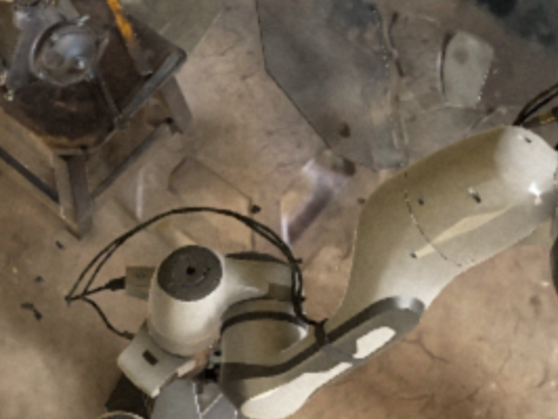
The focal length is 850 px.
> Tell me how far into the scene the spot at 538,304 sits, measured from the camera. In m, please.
Roughly 1.47 meters from the viewpoint.
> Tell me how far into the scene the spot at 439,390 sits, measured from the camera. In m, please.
Roughly 1.38 meters from the viewpoint.
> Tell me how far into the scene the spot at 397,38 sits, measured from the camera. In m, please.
Roughly 1.66 meters from the viewpoint.
